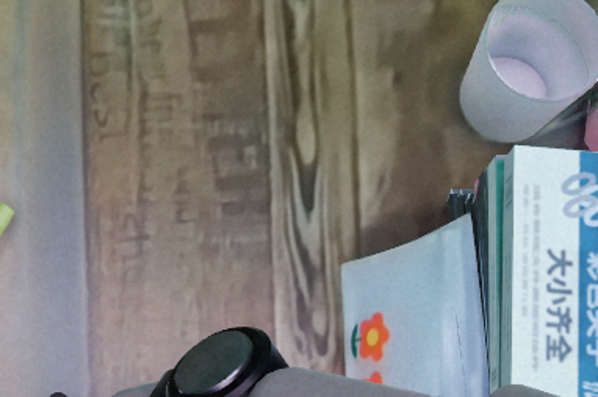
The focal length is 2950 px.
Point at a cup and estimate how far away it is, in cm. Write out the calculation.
Location: (550, 25)
Opposite edges: (477, 44), (590, 88)
Span in the image = sqrt((590 - 477)^2 + (88 - 44)^2) = 121 px
Physical span ≈ 7.3 cm
Depth = focal length * physical span / span in the image = 2950 * 7.3 / 121 = 178.0 cm
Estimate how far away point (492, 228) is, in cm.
173.1
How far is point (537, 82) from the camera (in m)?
1.898
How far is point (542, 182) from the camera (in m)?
1.696
